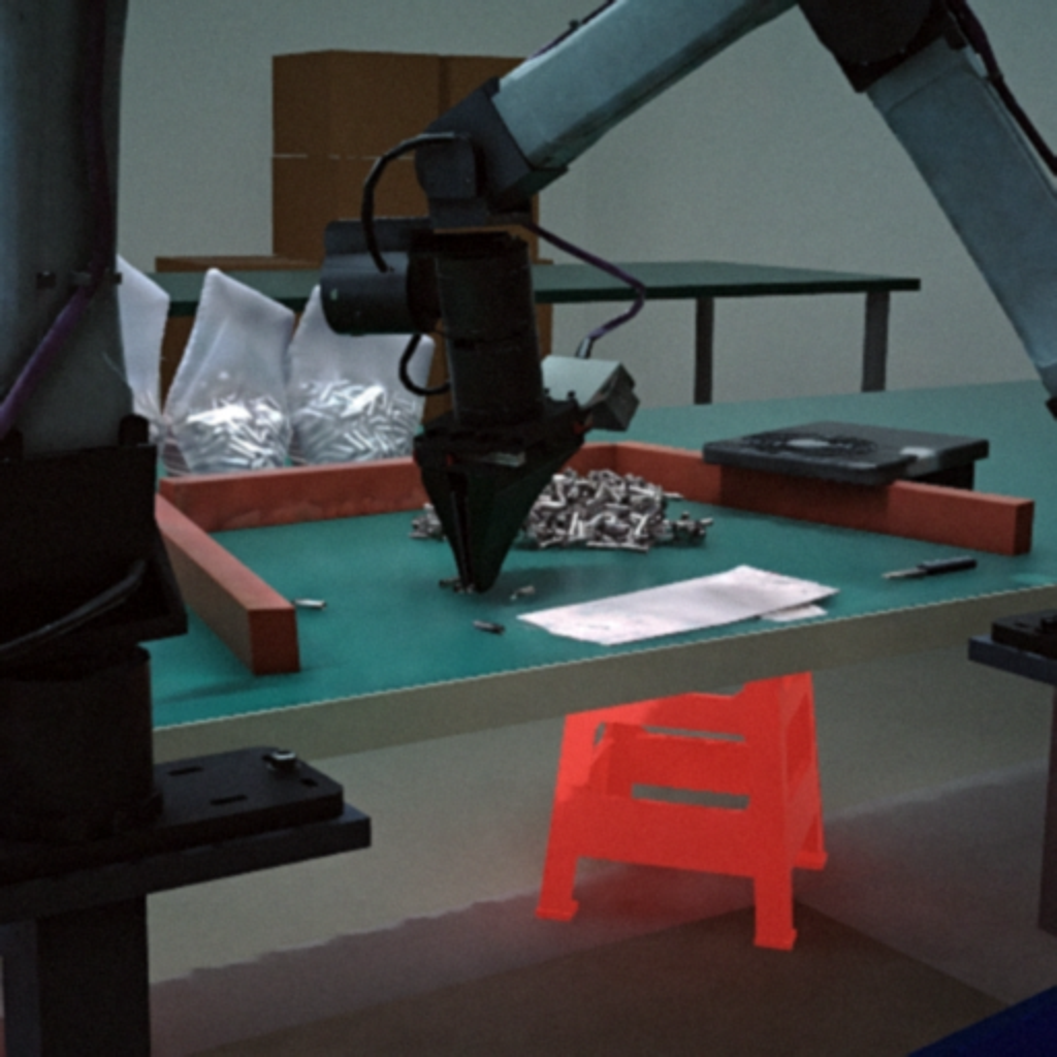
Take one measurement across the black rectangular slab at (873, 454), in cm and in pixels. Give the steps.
Real span ≈ 20.0 cm
Opposite edges: (729, 439), (974, 466)
Span in pixels = √((974 - 729)² + (466 - 439)²) = 246 px
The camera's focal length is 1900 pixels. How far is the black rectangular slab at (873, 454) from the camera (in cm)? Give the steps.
Distance from the camera = focal length × real span / span in pixels = 1900 × 20.0 / 246 = 154.5 cm
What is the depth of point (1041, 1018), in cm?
176.2
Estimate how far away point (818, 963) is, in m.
2.42
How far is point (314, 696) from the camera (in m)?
0.96
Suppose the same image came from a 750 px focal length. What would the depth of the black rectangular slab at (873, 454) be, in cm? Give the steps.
Distance from the camera = focal length × real span / span in pixels = 750 × 20.0 / 246 = 61.0 cm
